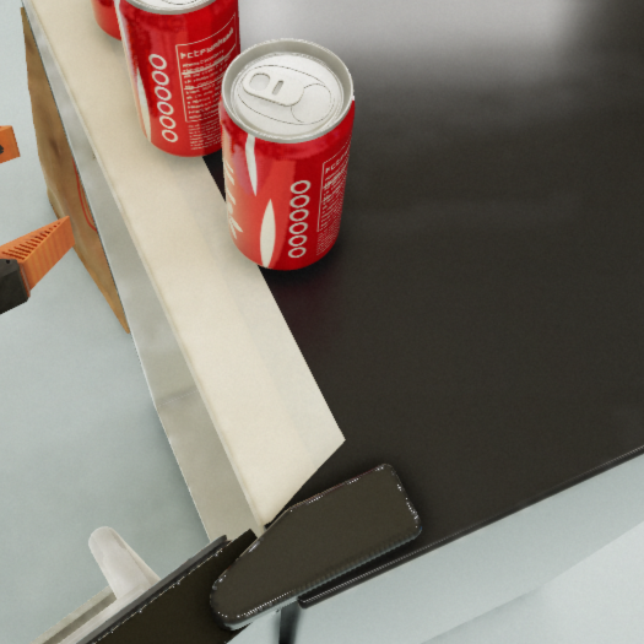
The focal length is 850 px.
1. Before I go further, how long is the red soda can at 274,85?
0.106m
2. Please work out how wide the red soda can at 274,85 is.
0.054m
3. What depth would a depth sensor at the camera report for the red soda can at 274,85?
0.342m
